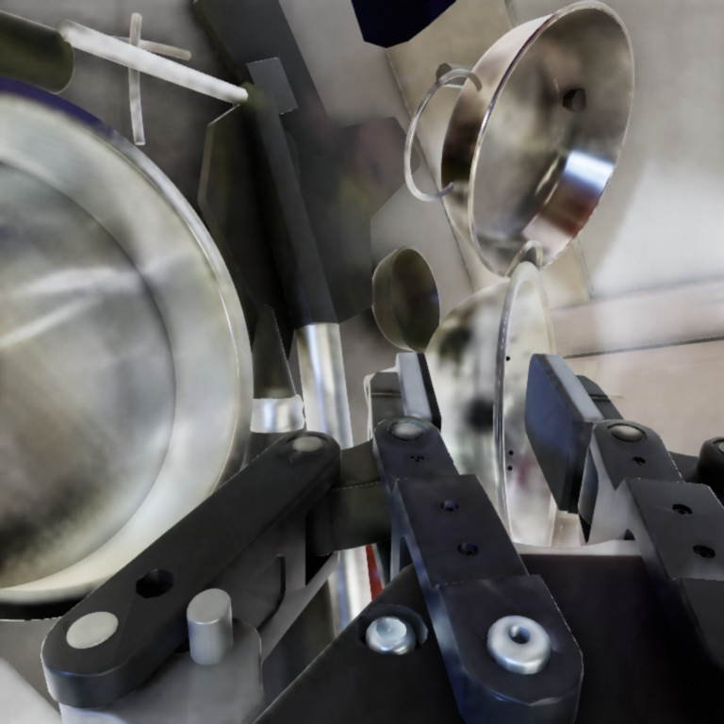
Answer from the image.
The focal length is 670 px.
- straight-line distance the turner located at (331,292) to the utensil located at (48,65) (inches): 4
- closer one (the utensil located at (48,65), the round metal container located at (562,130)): utensil
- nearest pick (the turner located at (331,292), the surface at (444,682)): surface at (444,682)
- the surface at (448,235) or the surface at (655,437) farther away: surface at (448,235)
